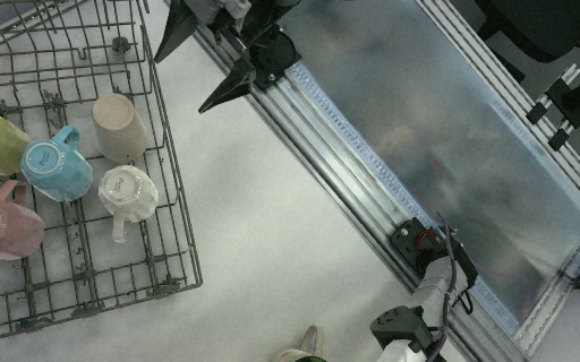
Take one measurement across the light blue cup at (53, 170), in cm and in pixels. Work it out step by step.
True size: about 8.5 cm
Opposite edges: (30, 183), (82, 156)
Size in pixels = sqrt((82 - 30)^2 + (183 - 156)^2) = 59 px
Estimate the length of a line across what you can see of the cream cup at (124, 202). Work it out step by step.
True size: about 8.5 cm
Opposite edges: (106, 209), (157, 192)
Size in pixels = sqrt((157 - 106)^2 + (209 - 192)^2) = 54 px
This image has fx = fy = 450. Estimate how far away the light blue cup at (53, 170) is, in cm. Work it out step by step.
Distance from the camera = focal length * true size / size in pixels = 450 * 8.5 / 59 = 64.8 cm
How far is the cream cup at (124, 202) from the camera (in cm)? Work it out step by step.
Distance from the camera = focal length * true size / size in pixels = 450 * 8.5 / 54 = 70.8 cm
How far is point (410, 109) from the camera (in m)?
1.06
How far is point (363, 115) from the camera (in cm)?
101.3
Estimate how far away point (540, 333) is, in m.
1.01
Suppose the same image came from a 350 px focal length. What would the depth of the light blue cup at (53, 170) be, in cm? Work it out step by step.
Distance from the camera = focal length * true size / size in pixels = 350 * 8.5 / 59 = 50.4 cm
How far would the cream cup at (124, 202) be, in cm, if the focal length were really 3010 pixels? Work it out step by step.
Distance from the camera = focal length * true size / size in pixels = 3010 * 8.5 / 54 = 473.8 cm
